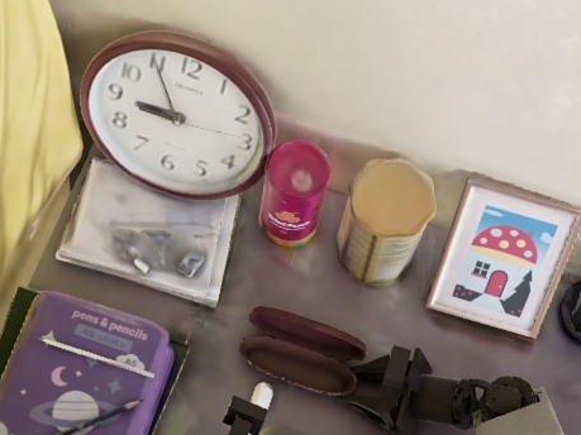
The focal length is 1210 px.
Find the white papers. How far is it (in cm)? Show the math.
Position in the image: (113, 242)
Opposite edges: (76, 206), (216, 245)
Size in pixels = sqrt((216 - 76)^2 + (245 - 206)^2) = 145 px
True size ≈ 19.5 cm
Distance = focal length * true size / size in pixels = 1210 * 19.5 / 145 = 162.7 cm
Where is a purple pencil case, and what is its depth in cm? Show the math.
Position in the image: (52, 381)
Opposite edges: (1, 378), (147, 431)
Size in pixels = sqrt((147 - 1)^2 + (431 - 378)^2) = 155 px
True size ≈ 18.8 cm
Distance = focal length * true size / size in pixels = 1210 * 18.8 / 155 = 146.8 cm
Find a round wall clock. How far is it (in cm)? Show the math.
Position in the image: (152, 113)
Opposite edges: (81, 82), (274, 146)
Size in pixels = sqrt((274 - 81)^2 + (146 - 82)^2) = 203 px
True size ≈ 26.0 cm
Distance = focal length * true size / size in pixels = 1210 * 26.0 / 203 = 155.0 cm
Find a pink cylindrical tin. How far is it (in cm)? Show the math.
Position in the image: (295, 224)
Opposite edges: (260, 209), (318, 220)
Size in pixels = sqrt((318 - 260)^2 + (220 - 209)^2) = 59 px
True size ≈ 7.9 cm
Distance = focal length * true size / size in pixels = 1210 * 7.9 / 59 = 162.0 cm
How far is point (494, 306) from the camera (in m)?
1.588
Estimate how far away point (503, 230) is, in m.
1.534
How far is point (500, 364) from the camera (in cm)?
158.1
